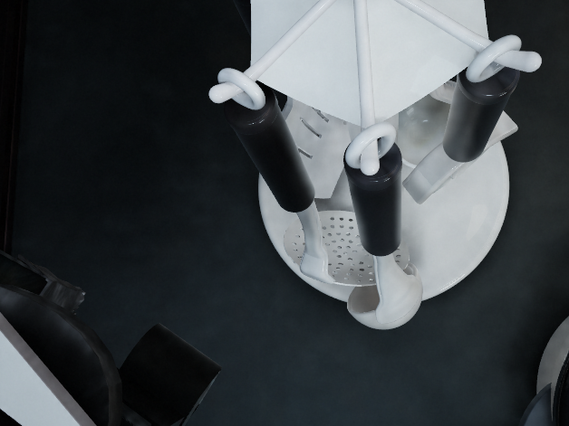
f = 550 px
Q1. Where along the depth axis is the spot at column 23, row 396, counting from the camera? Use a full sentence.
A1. The depth of the spot at column 23, row 396 is 84 millimetres.

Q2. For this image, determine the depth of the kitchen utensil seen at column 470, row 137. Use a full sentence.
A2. Measured from the camera, the kitchen utensil seen at column 470, row 137 is 157 millimetres away.

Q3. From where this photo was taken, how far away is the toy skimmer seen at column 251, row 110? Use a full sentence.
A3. The toy skimmer seen at column 251, row 110 is at a depth of 138 millimetres.

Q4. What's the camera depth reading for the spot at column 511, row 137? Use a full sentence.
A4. The spot at column 511, row 137 lies at roughly 308 millimetres from the camera.

